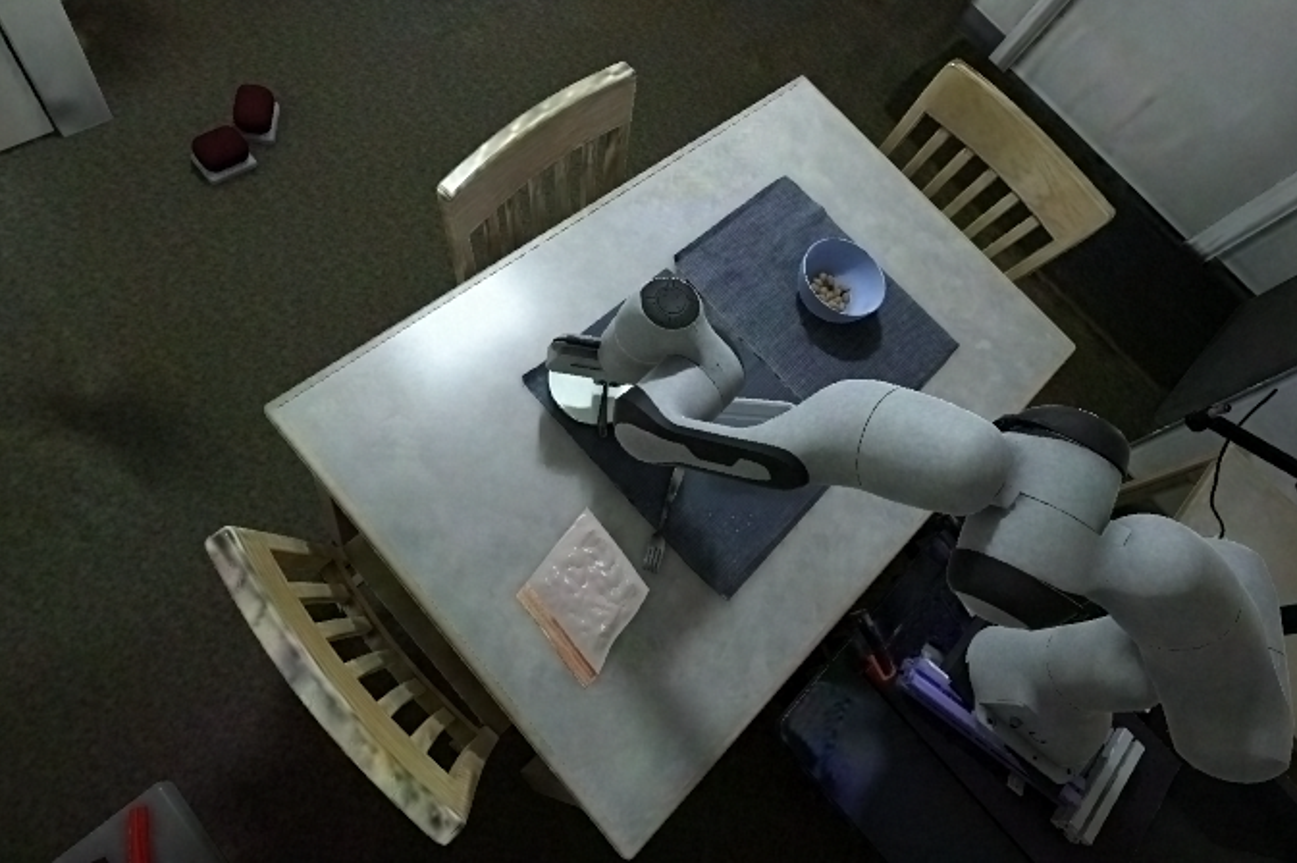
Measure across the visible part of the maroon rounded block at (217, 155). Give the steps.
Real size ≈ 14.4 cm
Endpoints: (196, 166), (246, 141)
Size in pixels = √((246 − 196)² + (166 − 141)²) = 56 px
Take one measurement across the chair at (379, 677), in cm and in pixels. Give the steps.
Real size ≈ 40.6 cm
Endpoints: (262, 531), (473, 794)
Size in pixels = √((473 − 262)² + (794 − 531)²) = 337 px
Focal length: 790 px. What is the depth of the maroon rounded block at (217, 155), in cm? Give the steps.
Distance = focal length × real size ÷ size in pixels = 790 × 14.4 ÷ 56 = 203.1 cm
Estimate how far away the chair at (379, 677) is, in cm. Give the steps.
Distance = focal length × real size ÷ size in pixels = 790 × 40.6 ÷ 337 = 95.2 cm
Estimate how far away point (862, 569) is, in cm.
120.1
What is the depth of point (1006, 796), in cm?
112.9
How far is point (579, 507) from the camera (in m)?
1.126
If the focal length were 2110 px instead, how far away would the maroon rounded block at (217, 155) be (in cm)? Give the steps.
Distance = focal length × real size ÷ size in pixels = 2110 × 14.4 ÷ 56 = 542.6 cm
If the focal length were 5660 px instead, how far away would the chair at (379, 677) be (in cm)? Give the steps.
Distance = focal length × real size ÷ size in pixels = 5660 × 40.6 ÷ 337 = 681.9 cm
